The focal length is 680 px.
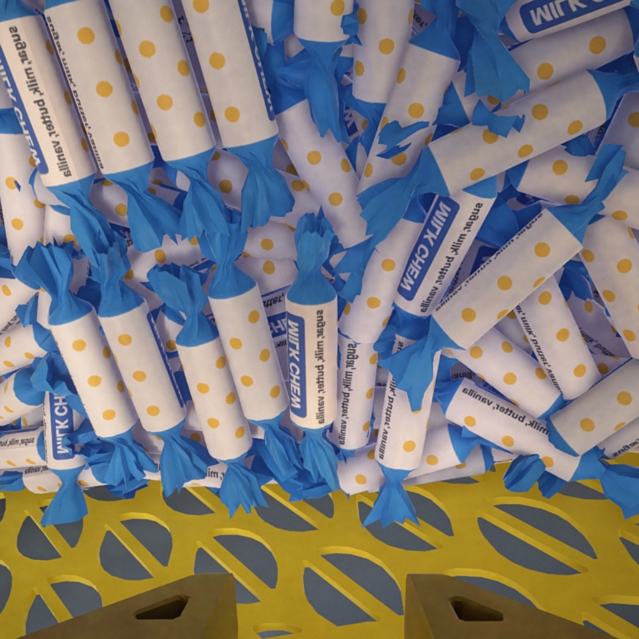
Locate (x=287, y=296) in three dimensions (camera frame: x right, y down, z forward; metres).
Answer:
(-0.007, -0.005, 0.160)

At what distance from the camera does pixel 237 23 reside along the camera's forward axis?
0.13 m

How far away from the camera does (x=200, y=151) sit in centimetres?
14.6

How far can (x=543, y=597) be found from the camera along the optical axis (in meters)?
0.16

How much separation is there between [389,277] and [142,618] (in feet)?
0.33

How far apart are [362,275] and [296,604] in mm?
86

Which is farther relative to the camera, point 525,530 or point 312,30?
point 525,530

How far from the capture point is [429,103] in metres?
0.14

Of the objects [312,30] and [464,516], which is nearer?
[312,30]

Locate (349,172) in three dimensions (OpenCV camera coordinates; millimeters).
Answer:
(7, -34, 156)

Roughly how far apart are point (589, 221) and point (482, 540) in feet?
0.29

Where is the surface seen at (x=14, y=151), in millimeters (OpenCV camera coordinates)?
(-73, -40, 164)

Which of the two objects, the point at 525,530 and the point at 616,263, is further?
the point at 525,530

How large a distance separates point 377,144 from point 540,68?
3.6 centimetres

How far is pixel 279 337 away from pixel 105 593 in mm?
90

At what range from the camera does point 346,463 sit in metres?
0.19

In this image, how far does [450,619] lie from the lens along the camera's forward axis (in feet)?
0.25

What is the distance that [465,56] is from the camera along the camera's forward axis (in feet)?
0.48

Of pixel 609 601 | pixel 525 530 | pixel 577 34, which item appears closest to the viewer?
pixel 577 34

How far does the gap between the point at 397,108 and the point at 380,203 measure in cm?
2.1

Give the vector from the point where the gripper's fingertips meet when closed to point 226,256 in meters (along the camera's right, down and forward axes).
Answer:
(-0.021, -0.053, 0.065)

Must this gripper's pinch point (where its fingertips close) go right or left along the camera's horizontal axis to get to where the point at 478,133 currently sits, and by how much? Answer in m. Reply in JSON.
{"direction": "right", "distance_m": 0.033}

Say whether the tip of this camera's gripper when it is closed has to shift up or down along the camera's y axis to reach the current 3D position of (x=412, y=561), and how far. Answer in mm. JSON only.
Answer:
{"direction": "down", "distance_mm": 25}

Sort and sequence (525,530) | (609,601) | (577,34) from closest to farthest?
(577,34), (609,601), (525,530)

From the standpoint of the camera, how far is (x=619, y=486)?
166 millimetres

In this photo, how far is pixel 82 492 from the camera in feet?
0.69

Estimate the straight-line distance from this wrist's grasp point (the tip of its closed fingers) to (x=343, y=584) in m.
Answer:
0.09
